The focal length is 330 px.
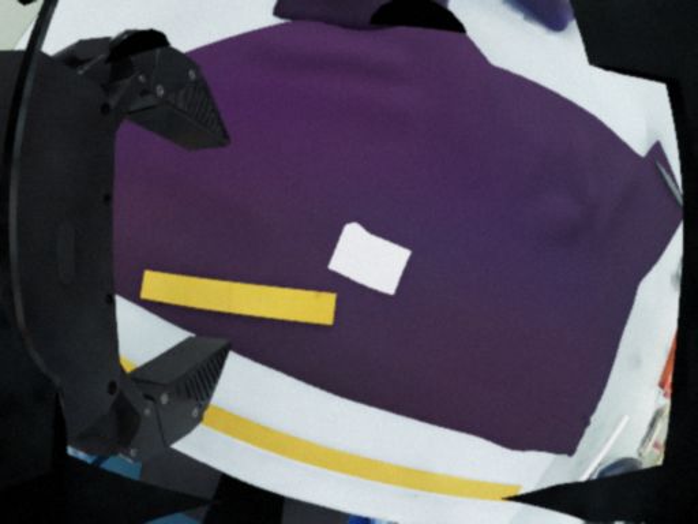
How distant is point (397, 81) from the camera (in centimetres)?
26.5

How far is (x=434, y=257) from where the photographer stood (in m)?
0.271

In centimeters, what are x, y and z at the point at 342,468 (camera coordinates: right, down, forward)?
(-0.6, 19.0, 26.3)

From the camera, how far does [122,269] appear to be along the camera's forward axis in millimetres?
245

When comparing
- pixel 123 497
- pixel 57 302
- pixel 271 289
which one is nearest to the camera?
pixel 123 497

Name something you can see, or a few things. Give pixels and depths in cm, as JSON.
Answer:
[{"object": "long yellow strip", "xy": [282, 446], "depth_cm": 25.8}]

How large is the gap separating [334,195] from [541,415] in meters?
0.309

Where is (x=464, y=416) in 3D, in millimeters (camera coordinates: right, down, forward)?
(109, 146, 275)

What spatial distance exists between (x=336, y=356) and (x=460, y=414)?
13.2cm

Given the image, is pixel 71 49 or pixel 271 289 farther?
pixel 271 289

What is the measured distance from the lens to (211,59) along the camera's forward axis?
9.91 inches

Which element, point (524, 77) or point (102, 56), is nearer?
point (102, 56)

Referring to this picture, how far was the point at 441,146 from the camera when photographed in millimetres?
269

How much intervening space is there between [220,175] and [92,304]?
217 millimetres

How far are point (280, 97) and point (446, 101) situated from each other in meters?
0.148

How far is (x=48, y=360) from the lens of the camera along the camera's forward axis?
4.4 cm

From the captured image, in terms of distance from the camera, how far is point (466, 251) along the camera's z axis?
27.4 cm

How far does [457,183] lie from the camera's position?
0.272 m
